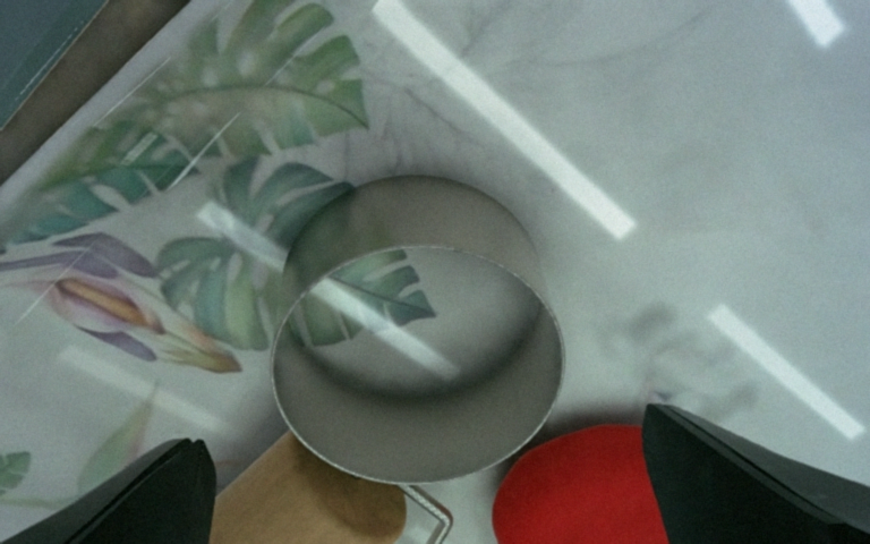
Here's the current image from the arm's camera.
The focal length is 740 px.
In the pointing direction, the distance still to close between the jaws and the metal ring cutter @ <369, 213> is 0.048 m.
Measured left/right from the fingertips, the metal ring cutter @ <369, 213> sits 0.011 m left.
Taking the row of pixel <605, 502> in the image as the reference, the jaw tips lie above it.
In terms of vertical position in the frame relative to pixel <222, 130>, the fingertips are further down.
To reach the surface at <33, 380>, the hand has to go left.
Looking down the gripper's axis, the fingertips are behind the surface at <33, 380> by 0.050 m.
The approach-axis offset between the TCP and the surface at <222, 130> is 0.068 m.
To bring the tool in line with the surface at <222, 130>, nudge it left.
